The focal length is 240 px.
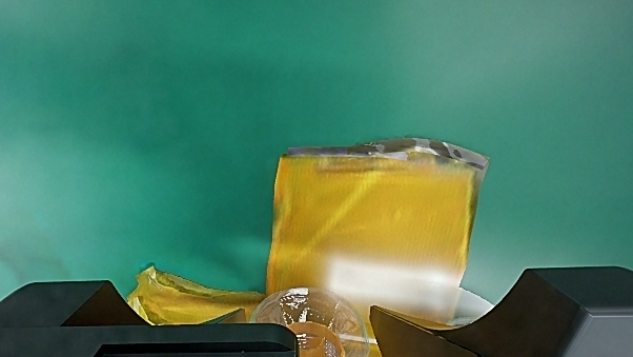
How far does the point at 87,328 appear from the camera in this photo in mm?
34

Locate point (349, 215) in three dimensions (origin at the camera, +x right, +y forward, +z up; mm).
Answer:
(20, 160, -25)

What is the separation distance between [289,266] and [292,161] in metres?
0.073

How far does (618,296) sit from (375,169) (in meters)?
0.114

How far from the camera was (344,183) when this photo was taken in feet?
0.515

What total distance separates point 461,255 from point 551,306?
129 mm

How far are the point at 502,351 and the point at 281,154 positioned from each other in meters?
0.128

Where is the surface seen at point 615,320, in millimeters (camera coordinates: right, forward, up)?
(47, 44, -23)

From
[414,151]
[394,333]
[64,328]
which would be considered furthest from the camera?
[414,151]

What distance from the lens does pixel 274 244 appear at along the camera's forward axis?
0.161 m

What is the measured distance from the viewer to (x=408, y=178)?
0.516 ft

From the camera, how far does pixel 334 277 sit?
0.165 m

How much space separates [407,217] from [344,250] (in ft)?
0.150

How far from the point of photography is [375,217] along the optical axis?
0.525 feet

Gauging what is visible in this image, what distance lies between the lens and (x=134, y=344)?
0.105 feet

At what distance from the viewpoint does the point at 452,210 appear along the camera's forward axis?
160 millimetres

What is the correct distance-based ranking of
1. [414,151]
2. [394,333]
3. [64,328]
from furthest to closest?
[414,151] → [394,333] → [64,328]

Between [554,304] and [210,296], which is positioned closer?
[554,304]

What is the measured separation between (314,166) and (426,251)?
9.1 cm

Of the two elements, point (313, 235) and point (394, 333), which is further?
point (313, 235)

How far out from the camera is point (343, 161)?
15.5 cm

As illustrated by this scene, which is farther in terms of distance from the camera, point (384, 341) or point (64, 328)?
point (384, 341)

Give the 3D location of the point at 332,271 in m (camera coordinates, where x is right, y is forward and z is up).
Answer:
(0.009, 0.164, -0.064)
